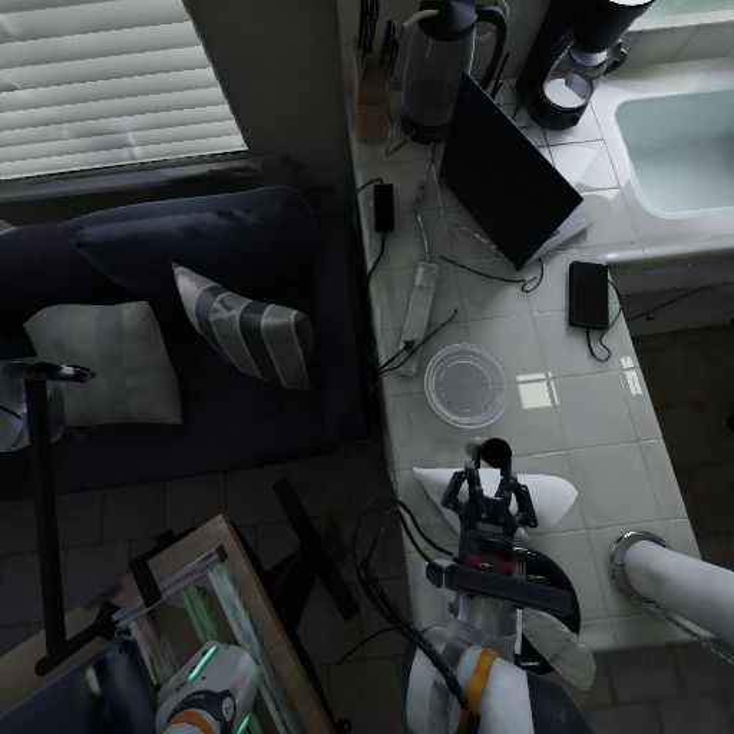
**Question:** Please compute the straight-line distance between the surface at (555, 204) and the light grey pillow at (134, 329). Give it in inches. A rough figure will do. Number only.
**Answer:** 47

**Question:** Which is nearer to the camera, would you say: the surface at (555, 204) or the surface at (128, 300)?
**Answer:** surface at (555, 204)

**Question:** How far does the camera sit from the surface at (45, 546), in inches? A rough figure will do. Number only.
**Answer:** 24

